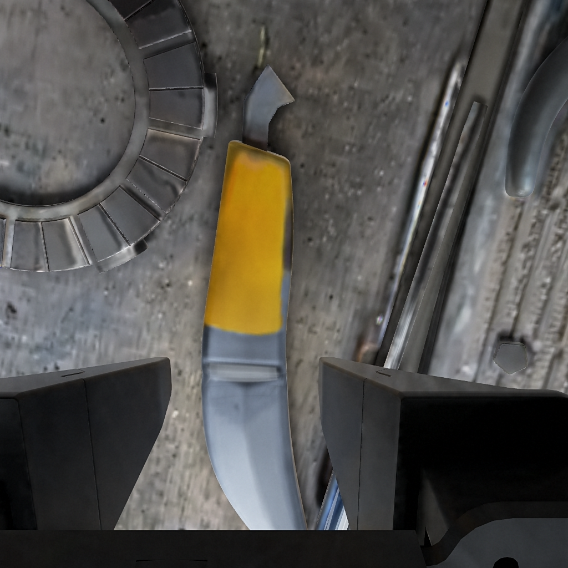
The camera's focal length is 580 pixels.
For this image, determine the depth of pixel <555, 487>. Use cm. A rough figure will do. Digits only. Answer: 8
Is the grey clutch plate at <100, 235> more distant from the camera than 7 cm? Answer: Yes.
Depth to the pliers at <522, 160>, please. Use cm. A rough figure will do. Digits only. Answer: 15
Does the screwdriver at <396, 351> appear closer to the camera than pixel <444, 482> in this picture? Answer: No.
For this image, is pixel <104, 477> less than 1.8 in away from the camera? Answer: No.
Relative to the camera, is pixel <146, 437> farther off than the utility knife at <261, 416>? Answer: No.
